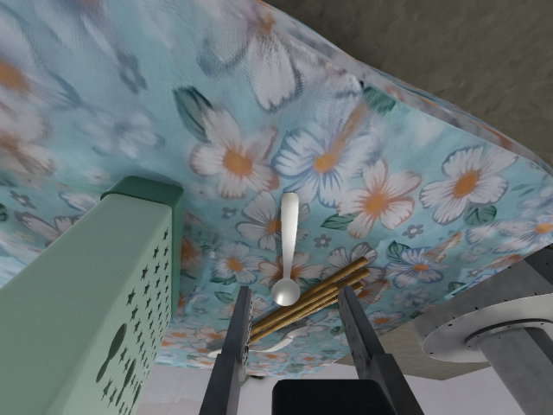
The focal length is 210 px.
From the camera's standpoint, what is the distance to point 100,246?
11.6 cm

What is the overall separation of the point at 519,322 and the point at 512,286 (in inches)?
5.84

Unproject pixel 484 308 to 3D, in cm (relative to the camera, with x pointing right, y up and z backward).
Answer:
(57.5, -27.9, -59.2)

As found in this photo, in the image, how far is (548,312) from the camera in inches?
23.87

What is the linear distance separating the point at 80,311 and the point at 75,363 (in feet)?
0.064

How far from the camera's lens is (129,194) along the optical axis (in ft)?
0.488

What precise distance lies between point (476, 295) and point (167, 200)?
0.843m

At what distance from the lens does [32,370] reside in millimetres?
75

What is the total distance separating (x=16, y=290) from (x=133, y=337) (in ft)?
0.239

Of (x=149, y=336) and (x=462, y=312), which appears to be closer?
(x=149, y=336)

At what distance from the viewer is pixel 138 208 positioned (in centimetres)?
14.4

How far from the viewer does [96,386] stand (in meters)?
0.103

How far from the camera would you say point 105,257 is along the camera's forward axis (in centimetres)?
11.2

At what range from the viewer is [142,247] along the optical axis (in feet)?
0.405

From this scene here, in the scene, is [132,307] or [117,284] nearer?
[117,284]

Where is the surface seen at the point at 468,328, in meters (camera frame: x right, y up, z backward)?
(0.604, -0.378, -0.672)

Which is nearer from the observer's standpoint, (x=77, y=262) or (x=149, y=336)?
(x=77, y=262)
